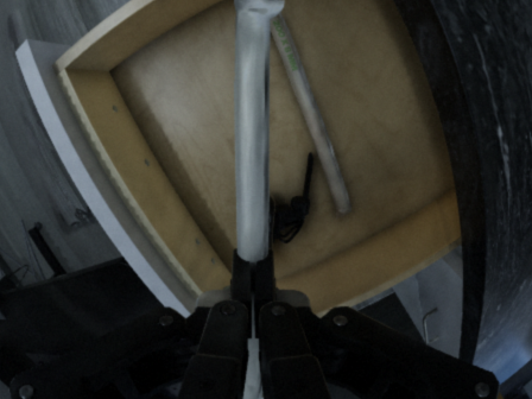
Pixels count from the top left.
would 8 inches of forward travel leave the gripper short of the wrapped straw at (305, 96)
Yes or no?
No
Gripper vs the wrapped straw at (305, 96) in the camera picture: move up or move down to point straight at it?
Up
Which side would I find the wrapped straw at (305, 96) on relative to my fingers, left or right?
Right
